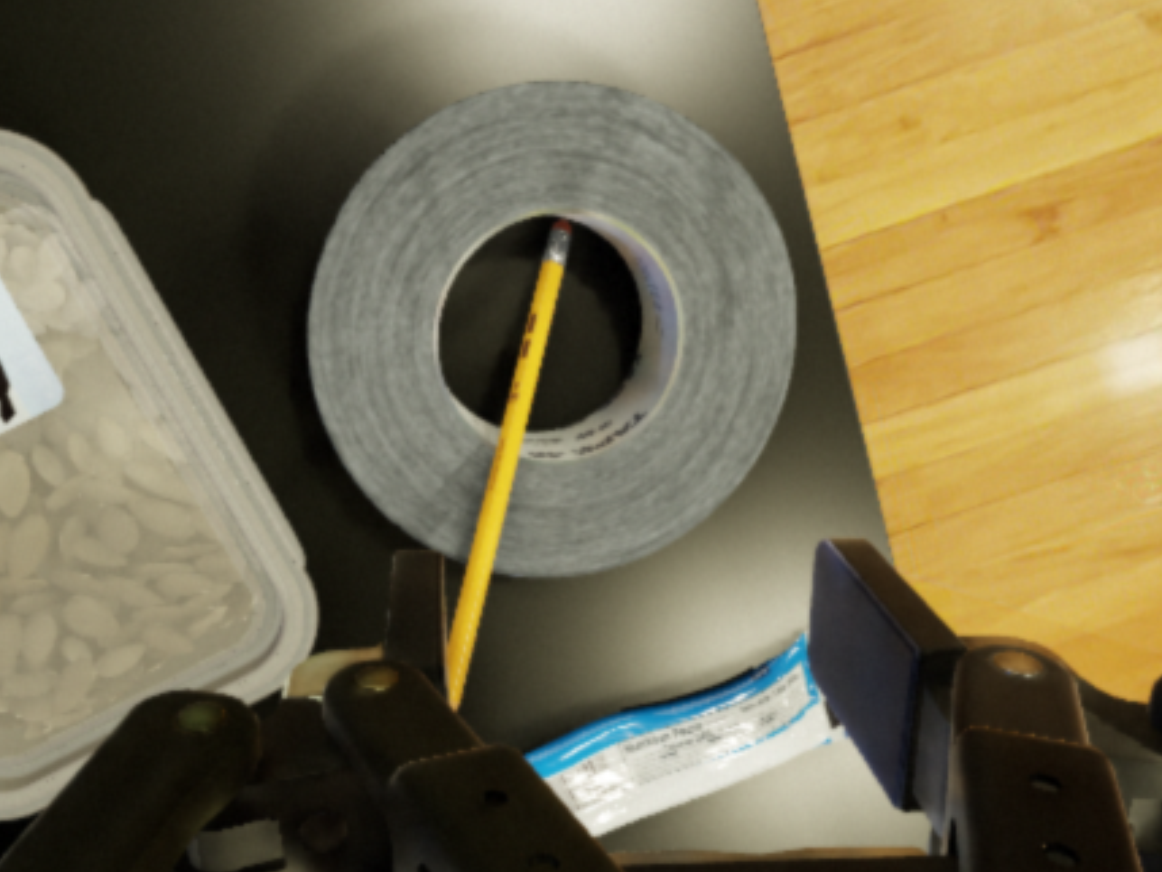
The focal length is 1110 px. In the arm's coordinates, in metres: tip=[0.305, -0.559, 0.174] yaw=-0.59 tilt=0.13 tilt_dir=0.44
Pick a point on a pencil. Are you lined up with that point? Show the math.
Pencil: at (505, 467)
Spot straight below the gripper: (476, 383)
Offset right in the image ≈ 0.003 m
Offset up in the image ≈ -0.019 m
Image right, in the arm's axes = (cos(yaw), sin(yaw)) = (cos(-0.59), sin(-0.59)) = (0.831, -0.556)
Image up, in the arm's axes = (-sin(yaw), cos(yaw)) = (0.556, 0.831)
Move = offset right · image right + offset up · image up = 0.003 · (0.831, -0.556) + (-0.019) · (0.556, 0.831) = (-0.008, -0.017) m
Target = tip + move = (0.305, -0.559) + (-0.008, -0.017) = (0.297, -0.576) m
Distance to move = √((-0.008)² + (-0.017)²) = 0.019 m
Lined up (within 0.02 m)? 0.019 < 0.02, so yes
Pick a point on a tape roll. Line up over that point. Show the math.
Tape roll: at (589, 488)
Spot straight below the gripper: (476, 383)
Offset right in the image ≈ 0.031 m
Offset up in the image ≈ -0.029 m
Image right, in the arm's axes = (cos(yaw), sin(yaw)) = (cos(-0.59), sin(-0.59)) = (0.831, -0.556)
Image up, in the arm's axes = (-sin(yaw), cos(yaw)) = (0.556, 0.831)
Move = offset right · image right + offset up · image up = 0.031 · (0.831, -0.556) + (-0.029) · (0.556, 0.831) = (0.010, -0.041) m
Target = tip + move = (0.305, -0.559) + (0.010, -0.041) = (0.315, -0.600) m
Distance to move = √(0.010² + (-0.041)²) = 0.042 m
Lined up already (within 0.02 m)? 0.042 ≥ 0.02, so no
